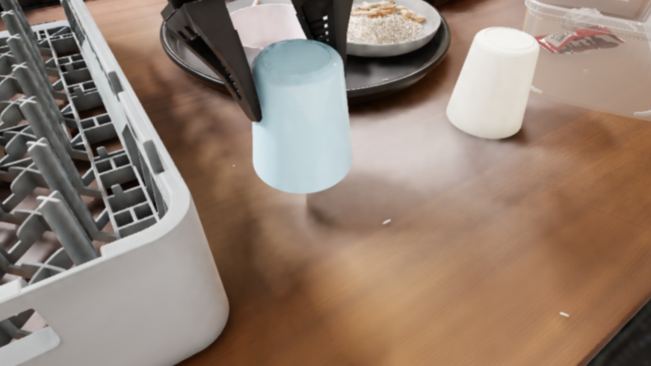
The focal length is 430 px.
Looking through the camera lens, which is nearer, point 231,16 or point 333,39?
point 333,39

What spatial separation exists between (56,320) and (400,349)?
0.590 ft

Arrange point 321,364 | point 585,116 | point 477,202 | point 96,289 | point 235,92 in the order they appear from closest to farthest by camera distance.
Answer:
1. point 96,289
2. point 321,364
3. point 235,92
4. point 477,202
5. point 585,116

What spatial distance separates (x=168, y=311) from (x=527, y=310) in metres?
0.220

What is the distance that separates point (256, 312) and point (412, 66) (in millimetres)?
348

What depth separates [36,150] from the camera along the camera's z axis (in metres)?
0.247

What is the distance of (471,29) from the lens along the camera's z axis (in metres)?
0.590

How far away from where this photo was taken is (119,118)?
1.090ft

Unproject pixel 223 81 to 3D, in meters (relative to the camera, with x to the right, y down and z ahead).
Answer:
(-0.065, -0.066, 0.276)

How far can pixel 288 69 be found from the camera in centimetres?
25.4

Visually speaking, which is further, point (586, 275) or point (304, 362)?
point (586, 275)

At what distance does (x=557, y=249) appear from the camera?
31.2 cm

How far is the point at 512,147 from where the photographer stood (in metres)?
0.399

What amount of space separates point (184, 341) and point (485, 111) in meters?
0.314

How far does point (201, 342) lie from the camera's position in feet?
0.819

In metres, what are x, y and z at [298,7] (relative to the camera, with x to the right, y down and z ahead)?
(-0.019, -0.123, 0.300)

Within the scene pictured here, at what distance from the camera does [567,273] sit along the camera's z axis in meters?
0.296
